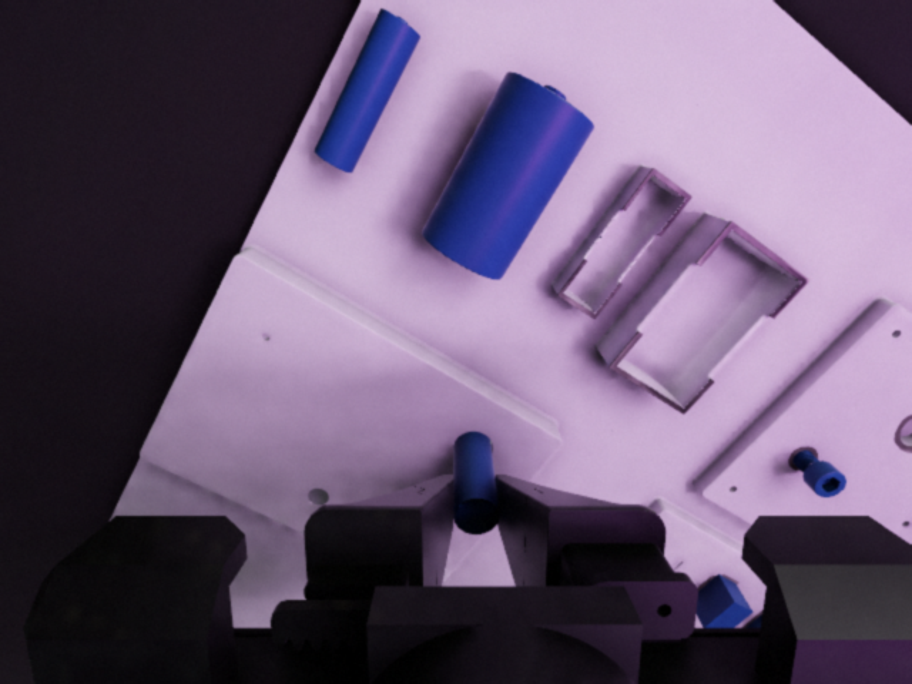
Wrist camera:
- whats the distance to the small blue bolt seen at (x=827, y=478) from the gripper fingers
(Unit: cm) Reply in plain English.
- roughly 14.2 cm
